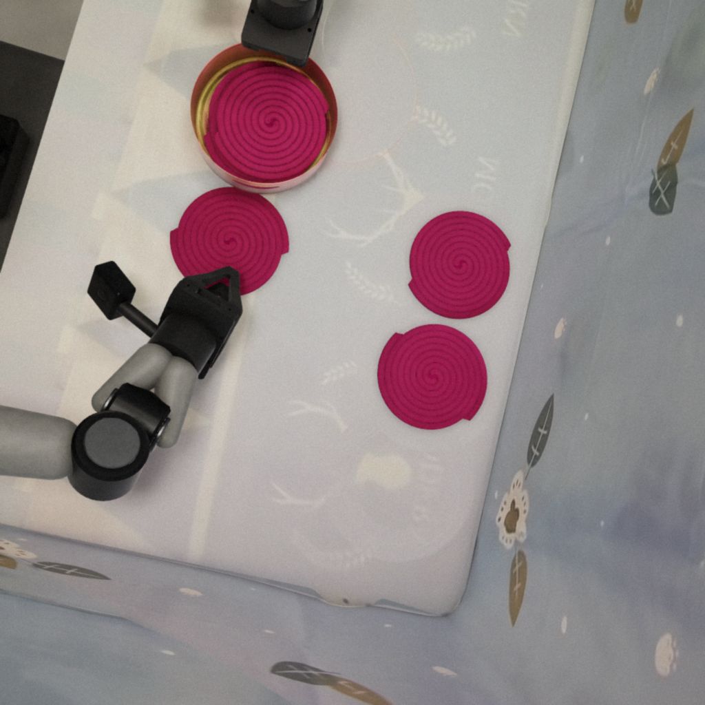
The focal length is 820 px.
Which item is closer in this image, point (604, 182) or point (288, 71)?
point (604, 182)

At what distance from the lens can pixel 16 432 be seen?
66.2cm

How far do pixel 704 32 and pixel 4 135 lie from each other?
1056 mm

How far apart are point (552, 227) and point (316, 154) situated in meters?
0.282

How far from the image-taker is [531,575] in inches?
29.89

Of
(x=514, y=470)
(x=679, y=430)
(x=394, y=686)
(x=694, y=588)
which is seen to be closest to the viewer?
(x=694, y=588)

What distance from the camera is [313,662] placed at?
0.662m

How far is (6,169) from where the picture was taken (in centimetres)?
135.5

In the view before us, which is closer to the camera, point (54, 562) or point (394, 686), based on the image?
point (394, 686)

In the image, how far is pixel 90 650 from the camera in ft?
1.811

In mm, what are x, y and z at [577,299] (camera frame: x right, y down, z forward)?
(222, -52, 806)

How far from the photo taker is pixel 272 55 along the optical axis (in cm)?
91.2

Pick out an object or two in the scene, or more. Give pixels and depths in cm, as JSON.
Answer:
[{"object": "magenta spiral disc", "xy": [445, 247], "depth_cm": 94.7}, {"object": "magenta mosquito coil", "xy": [250, 250], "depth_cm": 91.5}]

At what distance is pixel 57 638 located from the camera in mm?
561

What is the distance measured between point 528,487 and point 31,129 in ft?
3.600

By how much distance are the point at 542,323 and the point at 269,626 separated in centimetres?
42.4

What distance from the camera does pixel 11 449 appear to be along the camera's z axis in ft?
2.161

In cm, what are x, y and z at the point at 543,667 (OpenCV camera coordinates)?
(15.9, 26.2, 68.2)
